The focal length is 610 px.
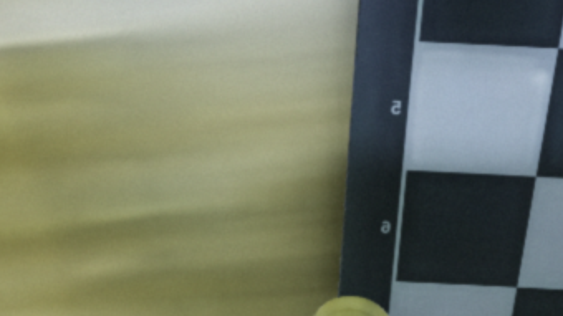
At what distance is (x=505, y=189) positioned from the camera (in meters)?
0.168

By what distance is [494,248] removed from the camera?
174mm

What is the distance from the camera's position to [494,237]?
0.173 metres

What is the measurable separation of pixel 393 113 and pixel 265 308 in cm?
8.9

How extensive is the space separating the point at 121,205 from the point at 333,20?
3.61 inches

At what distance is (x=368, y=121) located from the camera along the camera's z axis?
0.544ft

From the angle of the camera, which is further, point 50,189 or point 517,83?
point 50,189

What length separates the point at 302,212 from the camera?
20.0 centimetres

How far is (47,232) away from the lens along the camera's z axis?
0.703 ft

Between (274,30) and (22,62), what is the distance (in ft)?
0.251

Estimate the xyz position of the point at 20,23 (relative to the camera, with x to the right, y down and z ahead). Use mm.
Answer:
(-76, -40, 190)

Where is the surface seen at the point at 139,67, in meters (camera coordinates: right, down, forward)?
(-0.042, -0.027, 0.190)

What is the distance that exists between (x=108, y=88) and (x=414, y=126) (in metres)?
0.094

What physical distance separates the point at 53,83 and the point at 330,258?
10.2 centimetres

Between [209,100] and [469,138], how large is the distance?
7.9cm

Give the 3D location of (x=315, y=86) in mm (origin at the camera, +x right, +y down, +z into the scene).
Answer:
(11, -22, 185)

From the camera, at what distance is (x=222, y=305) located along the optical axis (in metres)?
0.216

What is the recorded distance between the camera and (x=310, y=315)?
21.4cm

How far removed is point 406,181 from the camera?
0.171 meters
